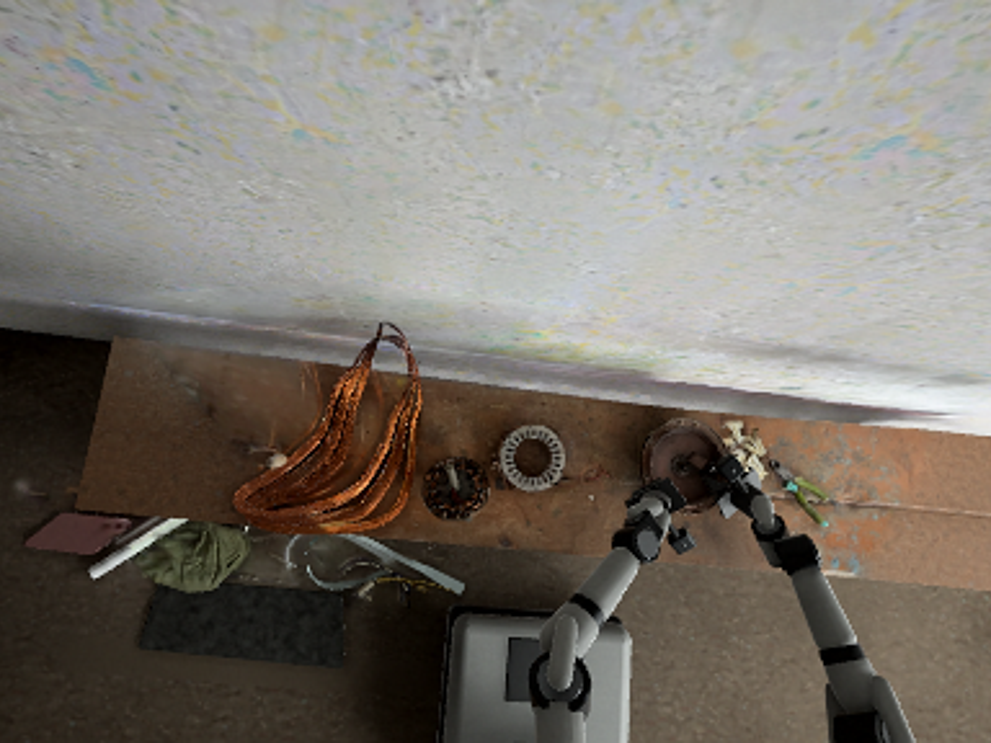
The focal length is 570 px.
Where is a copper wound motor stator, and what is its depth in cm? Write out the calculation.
Pixel: (460, 483)
Opposite edges: (420, 488), (490, 488)
Apparent size = 490 - 420 = 70 px
True size ≈ 14.2 cm
Distance = focal length * true size / apparent size = 570 * 14.2 / 70 = 115.6 cm
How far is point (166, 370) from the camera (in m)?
1.175
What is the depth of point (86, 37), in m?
0.420
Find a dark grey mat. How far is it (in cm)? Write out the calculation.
Pixel: (292, 635)
Opposite edges: (150, 612), (342, 631)
Apparent size = sqrt((342 - 150)^2 + (631 - 612)^2) = 193 px
True size ≈ 51.4 cm
Distance = focal length * true size / apparent size = 570 * 51.4 / 193 = 151.8 cm
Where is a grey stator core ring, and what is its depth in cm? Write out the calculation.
Pixel: (525, 486)
Opposite edges: (527, 423), (527, 492)
Apparent size = 492 - 423 = 69 px
True size ≈ 14.5 cm
Distance = focal length * true size / apparent size = 570 * 14.5 / 69 = 119.8 cm
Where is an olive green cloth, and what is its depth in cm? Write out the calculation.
Pixel: (184, 553)
Opposite edges: (173, 530), (219, 582)
Apparent size = sqrt((219 - 173)^2 + (582 - 530)^2) = 69 px
True size ≈ 19.0 cm
Distance = focal length * true size / apparent size = 570 * 19.0 / 69 = 157.0 cm
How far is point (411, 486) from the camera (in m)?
1.181
